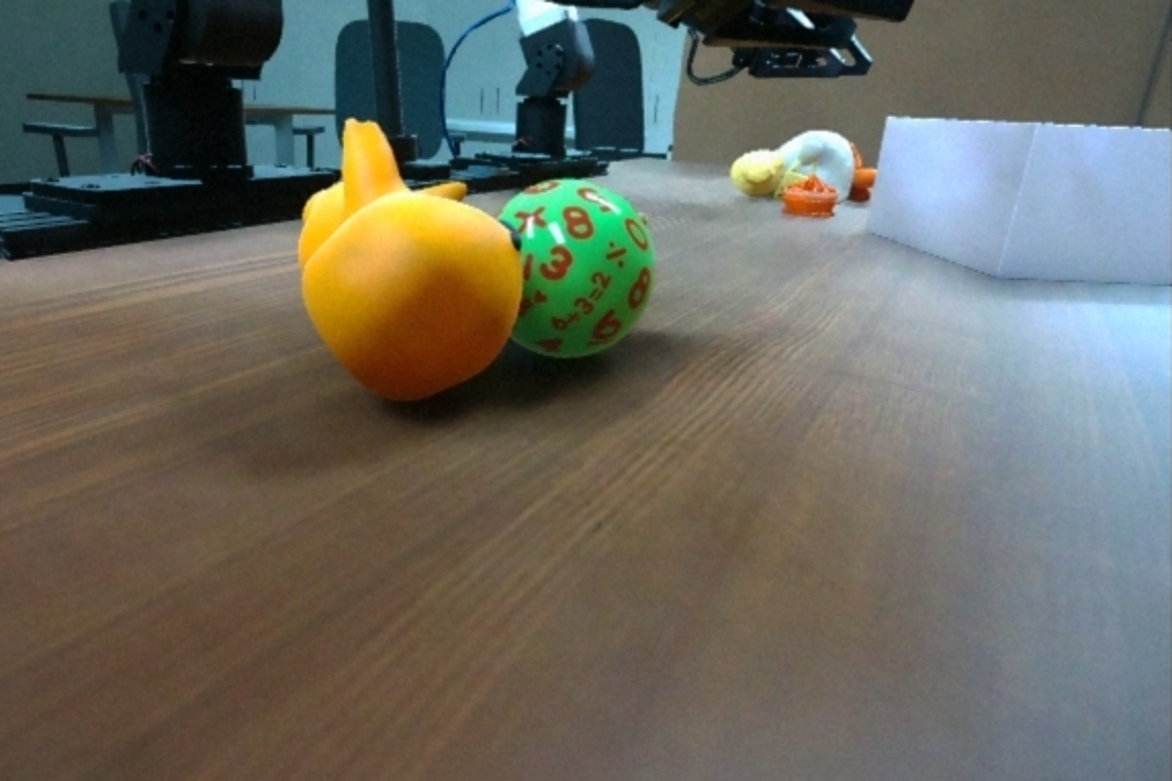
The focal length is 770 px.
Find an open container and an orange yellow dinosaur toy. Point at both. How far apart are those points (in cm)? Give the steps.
Open container: at (990, 191), depth ≈ 49.4 cm
Orange yellow dinosaur toy: at (428, 324), depth ≈ 21.4 cm
Difference across the image ≈ 34.7 cm
Depth difference = 49.4 − 21.4 = 28.0 cm
Total distance = √(difference across the image² + depth difference²) = √(34.7² + 28.0²) = 44.6 cm
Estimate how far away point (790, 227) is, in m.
0.66
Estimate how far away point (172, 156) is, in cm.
49.5
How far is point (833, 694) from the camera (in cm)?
13.1
